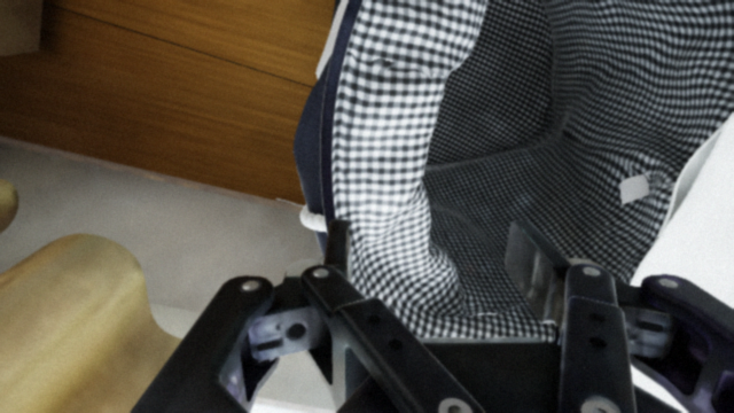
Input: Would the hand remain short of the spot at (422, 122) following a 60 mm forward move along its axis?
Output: Yes
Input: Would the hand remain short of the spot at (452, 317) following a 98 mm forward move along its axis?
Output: Yes
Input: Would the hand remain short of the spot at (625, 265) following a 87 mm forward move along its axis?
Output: Yes
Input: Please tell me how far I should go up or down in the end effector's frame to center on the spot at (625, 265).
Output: Move 11.4 cm down.
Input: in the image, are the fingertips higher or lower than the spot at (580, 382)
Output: The fingertips are higher in the image.
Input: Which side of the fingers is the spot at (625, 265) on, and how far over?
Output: Maybe 21.2 cm right.
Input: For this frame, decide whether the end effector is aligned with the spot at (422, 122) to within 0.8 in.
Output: No
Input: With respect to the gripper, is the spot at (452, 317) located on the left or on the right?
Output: Confirmed: right.
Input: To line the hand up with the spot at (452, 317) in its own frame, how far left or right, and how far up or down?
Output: The gripper should go 5.0 cm right and 13.6 cm down.
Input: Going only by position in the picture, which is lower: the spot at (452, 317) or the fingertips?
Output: In the picture, the spot at (452, 317) appears lower than the fingertips.
